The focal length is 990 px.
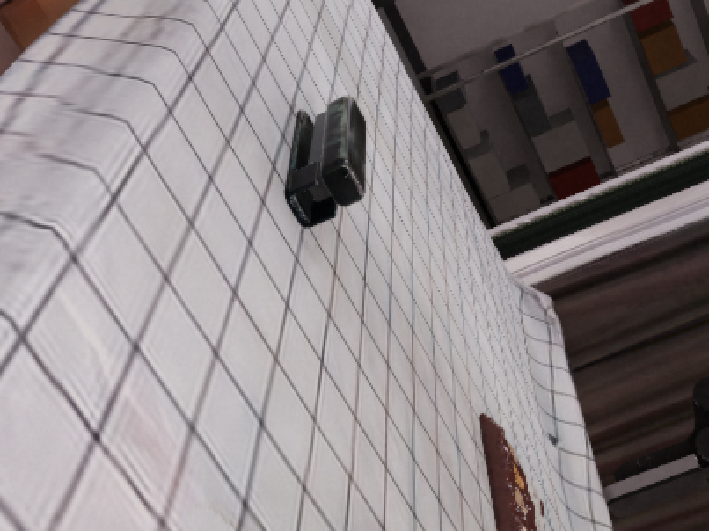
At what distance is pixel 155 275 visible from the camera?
378 millimetres

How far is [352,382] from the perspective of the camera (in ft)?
1.805

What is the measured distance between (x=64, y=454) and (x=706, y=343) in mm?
1071

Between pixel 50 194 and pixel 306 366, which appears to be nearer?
pixel 50 194

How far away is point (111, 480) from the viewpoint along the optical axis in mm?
301

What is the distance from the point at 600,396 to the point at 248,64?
0.796m

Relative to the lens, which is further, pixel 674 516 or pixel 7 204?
pixel 674 516

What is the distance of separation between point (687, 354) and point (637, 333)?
0.077m

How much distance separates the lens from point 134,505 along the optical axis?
308 mm

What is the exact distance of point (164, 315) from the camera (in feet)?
1.223

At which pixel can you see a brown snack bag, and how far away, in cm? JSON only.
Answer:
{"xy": [525, 501], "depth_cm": 77.9}

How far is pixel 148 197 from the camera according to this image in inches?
15.68

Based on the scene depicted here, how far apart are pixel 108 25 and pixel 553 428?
80.0 cm

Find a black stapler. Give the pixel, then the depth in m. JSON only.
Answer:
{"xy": [326, 159], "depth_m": 0.572}

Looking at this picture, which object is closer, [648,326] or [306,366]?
[306,366]

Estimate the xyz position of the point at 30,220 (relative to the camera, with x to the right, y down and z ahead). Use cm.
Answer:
(-10.6, -1.5, 32.6)

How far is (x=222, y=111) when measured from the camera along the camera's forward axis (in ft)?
1.709

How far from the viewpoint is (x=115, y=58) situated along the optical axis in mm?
466

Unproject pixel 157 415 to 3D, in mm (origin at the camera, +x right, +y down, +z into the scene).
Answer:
(-67, 51, 340)
